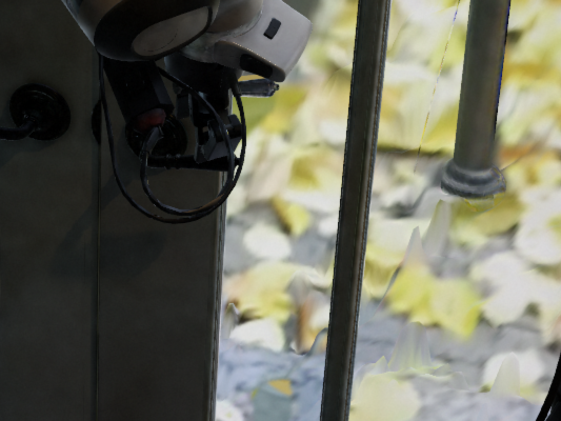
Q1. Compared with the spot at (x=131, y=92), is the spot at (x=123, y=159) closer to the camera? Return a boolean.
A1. false

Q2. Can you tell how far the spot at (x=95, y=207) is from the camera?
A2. about 2.13 m

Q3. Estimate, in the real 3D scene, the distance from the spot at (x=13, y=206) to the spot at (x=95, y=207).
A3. about 0.10 m

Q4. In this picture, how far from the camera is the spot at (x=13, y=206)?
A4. about 2.16 m

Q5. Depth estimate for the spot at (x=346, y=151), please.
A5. about 2.01 m

